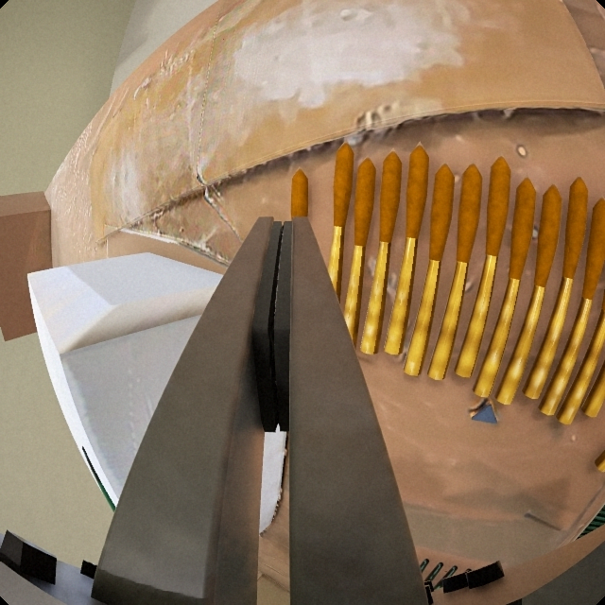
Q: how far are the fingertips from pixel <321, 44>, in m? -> 0.085
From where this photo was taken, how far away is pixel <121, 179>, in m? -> 0.178
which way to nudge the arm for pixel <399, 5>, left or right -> right
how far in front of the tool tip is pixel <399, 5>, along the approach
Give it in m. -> 0.031
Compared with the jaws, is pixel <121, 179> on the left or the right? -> left
